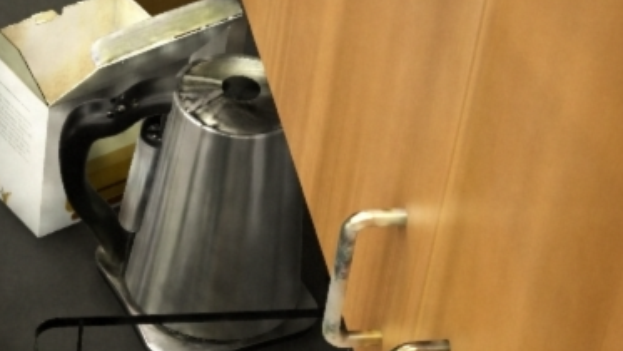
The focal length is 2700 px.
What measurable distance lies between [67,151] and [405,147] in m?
0.814

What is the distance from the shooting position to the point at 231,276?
2.329 metres

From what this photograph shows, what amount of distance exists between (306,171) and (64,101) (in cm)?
63.4

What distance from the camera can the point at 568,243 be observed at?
1283 mm

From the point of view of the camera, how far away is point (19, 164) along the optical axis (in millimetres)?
2449

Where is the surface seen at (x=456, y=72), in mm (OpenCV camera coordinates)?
(78, -55, 1449)

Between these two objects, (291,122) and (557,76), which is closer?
(557,76)

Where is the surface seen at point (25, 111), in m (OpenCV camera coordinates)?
(-0.255, -0.057, 2.404)

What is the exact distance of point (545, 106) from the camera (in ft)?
4.286

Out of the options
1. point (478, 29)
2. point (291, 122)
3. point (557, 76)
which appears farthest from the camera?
point (291, 122)

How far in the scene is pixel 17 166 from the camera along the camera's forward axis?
2453 millimetres

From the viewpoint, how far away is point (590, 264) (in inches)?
49.45

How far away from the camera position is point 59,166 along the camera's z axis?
7.960 feet

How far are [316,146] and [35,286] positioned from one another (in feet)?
2.381

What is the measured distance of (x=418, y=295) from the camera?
1.539 m

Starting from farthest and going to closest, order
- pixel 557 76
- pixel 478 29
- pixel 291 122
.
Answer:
pixel 291 122 > pixel 478 29 > pixel 557 76

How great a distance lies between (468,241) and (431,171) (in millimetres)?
79

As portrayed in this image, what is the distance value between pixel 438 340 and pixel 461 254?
5.7 centimetres

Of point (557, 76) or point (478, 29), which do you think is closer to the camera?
point (557, 76)

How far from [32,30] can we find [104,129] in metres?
0.206

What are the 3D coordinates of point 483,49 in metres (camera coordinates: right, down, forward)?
(0.088, -0.065, 1.395)

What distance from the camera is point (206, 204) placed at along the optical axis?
2289 mm
